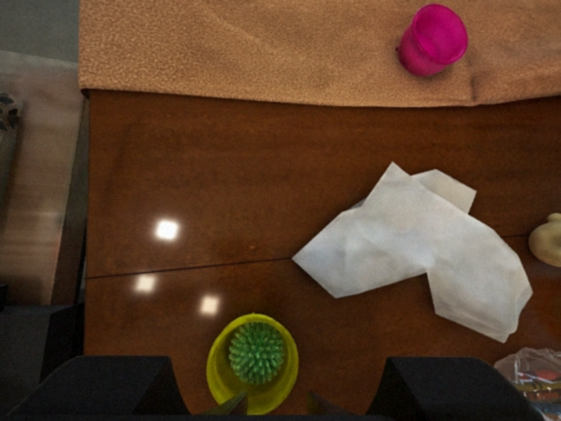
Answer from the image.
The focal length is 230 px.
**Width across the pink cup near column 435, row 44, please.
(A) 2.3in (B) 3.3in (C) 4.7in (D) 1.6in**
A

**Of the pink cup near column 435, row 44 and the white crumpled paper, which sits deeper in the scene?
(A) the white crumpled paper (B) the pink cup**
B

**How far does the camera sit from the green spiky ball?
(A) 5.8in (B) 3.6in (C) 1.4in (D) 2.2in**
A

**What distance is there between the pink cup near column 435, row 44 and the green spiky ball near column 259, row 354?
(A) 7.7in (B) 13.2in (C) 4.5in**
B

